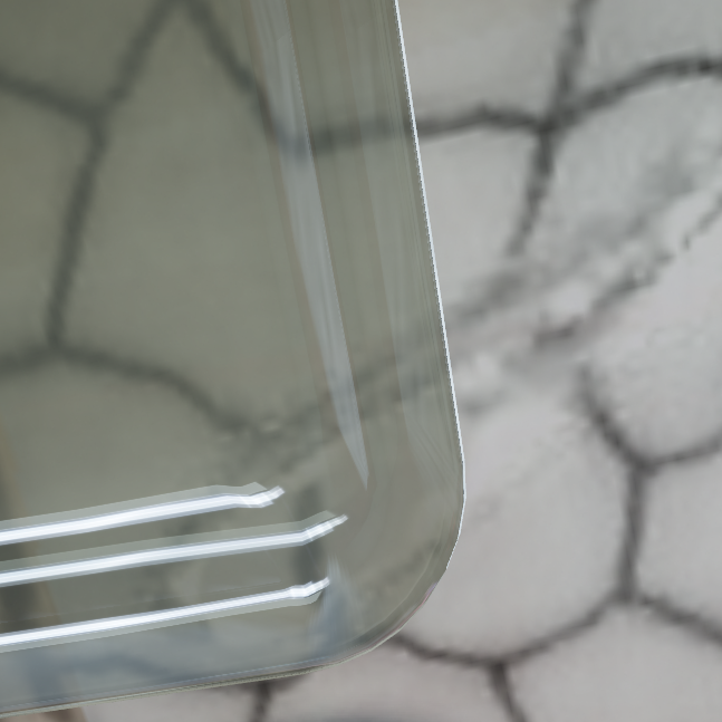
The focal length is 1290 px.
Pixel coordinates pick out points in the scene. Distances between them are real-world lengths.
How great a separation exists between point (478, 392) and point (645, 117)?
0.087 ft

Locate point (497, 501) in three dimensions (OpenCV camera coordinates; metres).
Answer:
(0.012, 0.013, 0.114)

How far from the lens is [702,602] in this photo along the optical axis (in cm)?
11.7

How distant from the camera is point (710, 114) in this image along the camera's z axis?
0.341 ft

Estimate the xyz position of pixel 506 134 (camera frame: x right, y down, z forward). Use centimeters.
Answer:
(1.2, -1.8, 10.5)

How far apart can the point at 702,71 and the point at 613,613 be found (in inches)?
1.91

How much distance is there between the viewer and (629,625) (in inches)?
4.63

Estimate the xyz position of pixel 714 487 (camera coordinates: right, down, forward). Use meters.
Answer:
(0.032, 0.011, 0.113)

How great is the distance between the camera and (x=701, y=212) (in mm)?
106

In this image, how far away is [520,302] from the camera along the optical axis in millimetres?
109

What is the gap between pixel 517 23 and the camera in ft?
0.34

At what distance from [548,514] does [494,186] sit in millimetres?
30

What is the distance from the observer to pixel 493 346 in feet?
0.36

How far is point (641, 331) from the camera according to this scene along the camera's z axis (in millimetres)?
109

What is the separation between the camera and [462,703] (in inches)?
4.73
